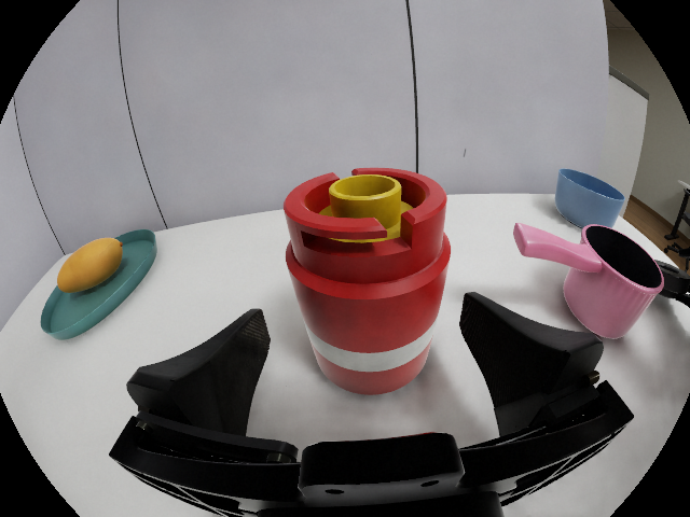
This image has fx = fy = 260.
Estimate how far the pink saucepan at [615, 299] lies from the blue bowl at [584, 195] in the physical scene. 188 mm
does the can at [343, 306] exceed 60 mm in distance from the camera Yes
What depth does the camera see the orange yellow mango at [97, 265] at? 209 mm
